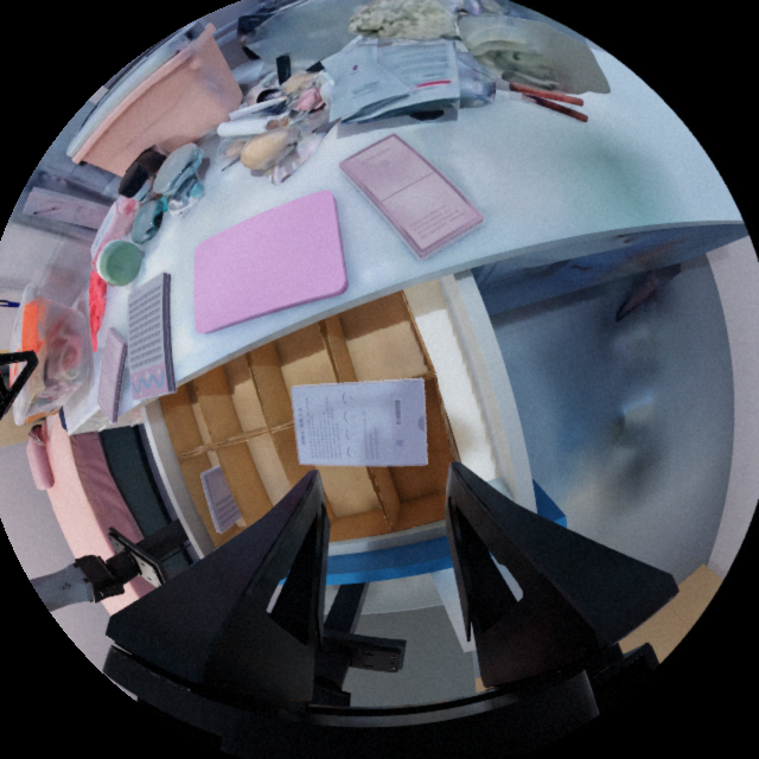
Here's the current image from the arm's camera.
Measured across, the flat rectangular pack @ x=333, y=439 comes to 97 mm.
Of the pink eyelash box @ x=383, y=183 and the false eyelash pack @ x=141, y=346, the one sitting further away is the false eyelash pack.
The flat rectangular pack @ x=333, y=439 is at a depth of 314 mm.
